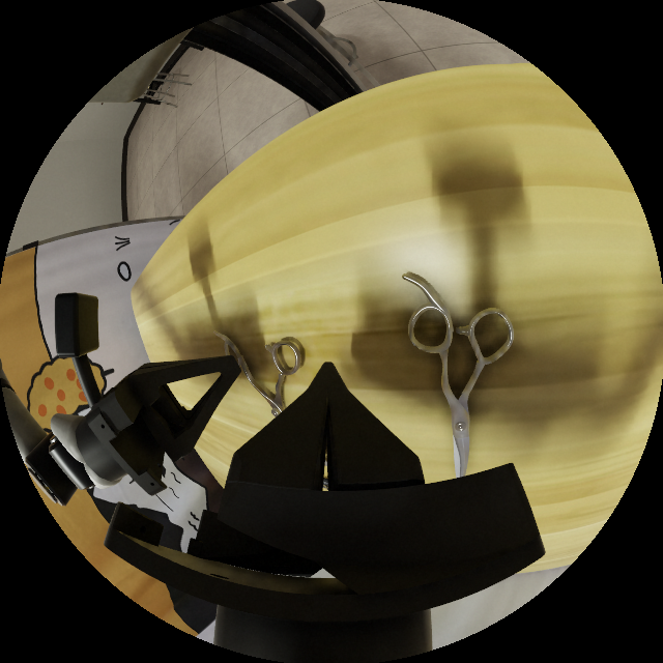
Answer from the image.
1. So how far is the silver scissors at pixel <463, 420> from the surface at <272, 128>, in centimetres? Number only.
132.8
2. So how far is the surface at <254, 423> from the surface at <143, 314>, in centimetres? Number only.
32.5
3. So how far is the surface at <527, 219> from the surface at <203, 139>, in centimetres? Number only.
187.5
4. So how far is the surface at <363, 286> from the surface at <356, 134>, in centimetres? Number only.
8.9
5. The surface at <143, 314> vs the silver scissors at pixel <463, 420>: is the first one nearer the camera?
no
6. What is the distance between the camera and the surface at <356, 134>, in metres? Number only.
0.093
